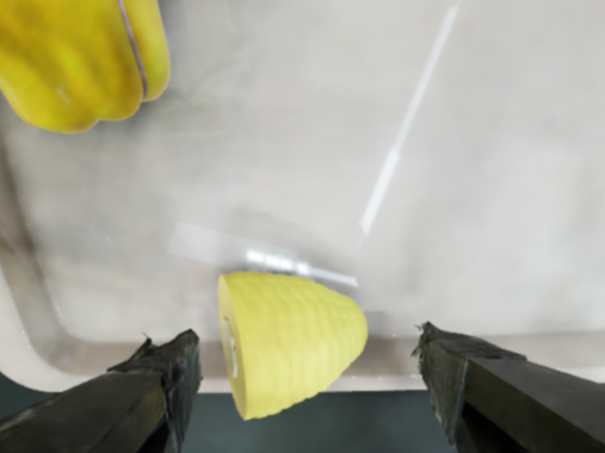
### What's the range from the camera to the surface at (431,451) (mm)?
190

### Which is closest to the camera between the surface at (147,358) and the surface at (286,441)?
surface at (147,358)

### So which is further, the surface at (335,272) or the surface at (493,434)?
surface at (335,272)

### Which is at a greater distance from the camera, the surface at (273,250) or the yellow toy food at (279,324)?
surface at (273,250)

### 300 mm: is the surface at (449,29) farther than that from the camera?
No.

